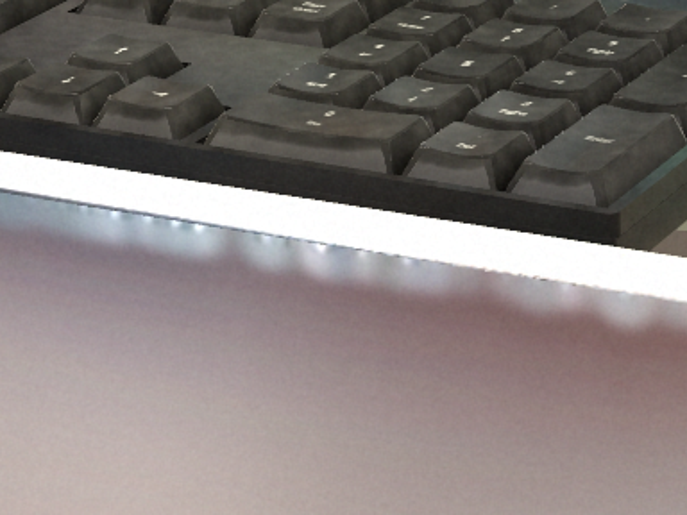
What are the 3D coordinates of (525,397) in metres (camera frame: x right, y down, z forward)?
(0.027, 0.021, 0.508)

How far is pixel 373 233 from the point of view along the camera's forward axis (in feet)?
1.699

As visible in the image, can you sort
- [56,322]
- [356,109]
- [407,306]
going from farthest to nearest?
[356,109] > [56,322] > [407,306]

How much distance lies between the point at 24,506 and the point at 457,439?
85mm

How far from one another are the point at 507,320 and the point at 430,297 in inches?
0.50

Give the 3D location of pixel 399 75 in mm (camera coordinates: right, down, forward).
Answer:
(10, -33, 616)

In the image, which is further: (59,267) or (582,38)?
(582,38)

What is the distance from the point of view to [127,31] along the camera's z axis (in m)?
0.650

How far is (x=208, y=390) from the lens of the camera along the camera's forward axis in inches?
21.10

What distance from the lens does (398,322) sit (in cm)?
51.4

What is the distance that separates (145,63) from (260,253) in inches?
4.26

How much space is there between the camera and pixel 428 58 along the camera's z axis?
62.6 cm

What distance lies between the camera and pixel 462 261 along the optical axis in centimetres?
50.6

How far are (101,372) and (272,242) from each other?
0.142 ft

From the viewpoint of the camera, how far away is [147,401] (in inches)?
21.36

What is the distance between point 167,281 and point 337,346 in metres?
0.030

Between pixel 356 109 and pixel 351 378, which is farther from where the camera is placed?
pixel 356 109

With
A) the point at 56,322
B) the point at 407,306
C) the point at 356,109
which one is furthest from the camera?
the point at 356,109

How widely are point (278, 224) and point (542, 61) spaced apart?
10.5 centimetres

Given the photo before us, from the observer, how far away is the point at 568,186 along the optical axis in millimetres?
560

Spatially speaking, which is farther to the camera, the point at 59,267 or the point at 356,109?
the point at 356,109

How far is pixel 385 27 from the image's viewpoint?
0.635m

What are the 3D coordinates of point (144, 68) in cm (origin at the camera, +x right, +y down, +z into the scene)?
(-3.7, -3.5, 62.0)
